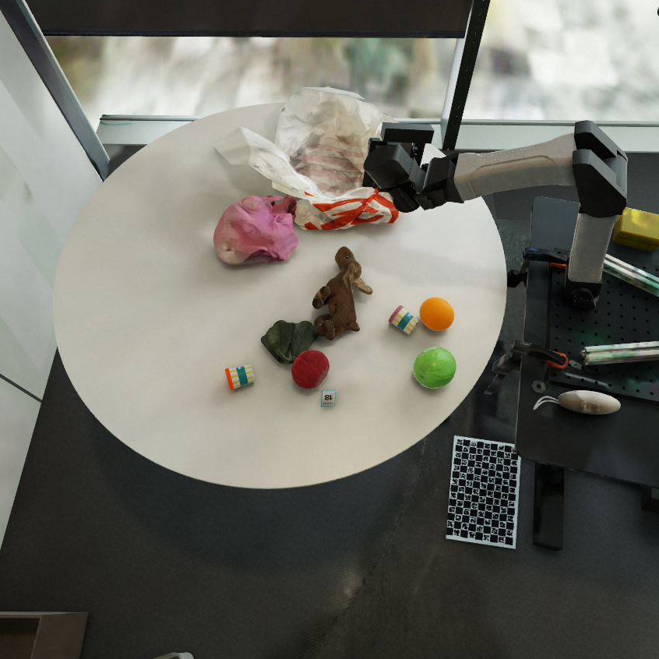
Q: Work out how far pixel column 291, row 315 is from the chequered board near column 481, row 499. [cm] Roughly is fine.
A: About 97 centimetres.
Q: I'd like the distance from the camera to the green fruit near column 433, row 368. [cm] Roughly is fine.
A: About 99 centimetres.
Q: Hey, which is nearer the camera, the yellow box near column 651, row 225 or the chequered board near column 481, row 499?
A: The yellow box.
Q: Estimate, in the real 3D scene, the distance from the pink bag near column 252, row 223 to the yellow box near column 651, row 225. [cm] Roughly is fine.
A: About 84 centimetres.
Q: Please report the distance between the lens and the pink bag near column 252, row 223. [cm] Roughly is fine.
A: About 112 centimetres.
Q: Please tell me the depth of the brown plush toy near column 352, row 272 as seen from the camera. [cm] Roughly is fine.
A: About 112 centimetres.
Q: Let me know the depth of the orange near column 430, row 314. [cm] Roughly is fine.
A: About 106 centimetres.
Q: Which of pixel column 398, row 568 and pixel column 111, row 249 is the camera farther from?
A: Pixel column 398, row 568.
